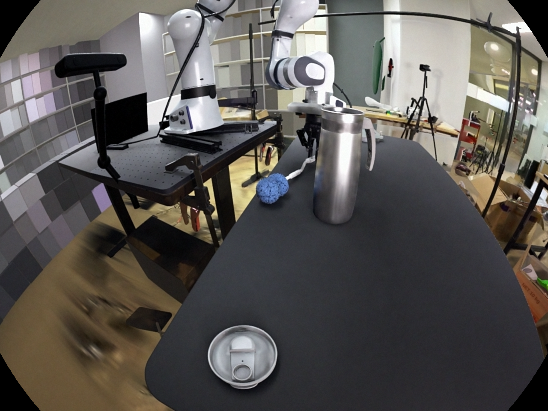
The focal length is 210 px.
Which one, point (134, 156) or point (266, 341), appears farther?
point (134, 156)

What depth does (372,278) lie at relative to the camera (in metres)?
0.320

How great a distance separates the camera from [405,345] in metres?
0.214

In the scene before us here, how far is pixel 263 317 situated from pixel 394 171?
0.644 meters

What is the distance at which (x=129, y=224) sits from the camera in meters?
1.395

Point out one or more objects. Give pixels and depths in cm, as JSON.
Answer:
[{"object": "silver flask", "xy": [336, 167], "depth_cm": 37.5}, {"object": "brush", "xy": [273, 184], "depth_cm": 48.4}, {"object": "flask lid", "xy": [241, 369], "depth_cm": 19.9}]

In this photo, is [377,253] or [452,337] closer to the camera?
[452,337]

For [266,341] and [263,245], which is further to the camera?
[263,245]

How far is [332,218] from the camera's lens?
0.434 m

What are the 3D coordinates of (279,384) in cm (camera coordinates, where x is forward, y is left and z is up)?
(19.5, -0.7, -21.5)

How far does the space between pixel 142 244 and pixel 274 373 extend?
931 mm

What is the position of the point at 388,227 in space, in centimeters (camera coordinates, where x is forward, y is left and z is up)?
(42.6, -25.3, -4.9)

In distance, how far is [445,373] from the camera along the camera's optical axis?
159 mm

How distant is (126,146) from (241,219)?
694mm

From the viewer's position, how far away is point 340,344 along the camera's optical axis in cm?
23.4

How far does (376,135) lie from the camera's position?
3.130ft

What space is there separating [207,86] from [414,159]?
843 millimetres

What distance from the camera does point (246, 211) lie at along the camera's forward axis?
1.627 feet
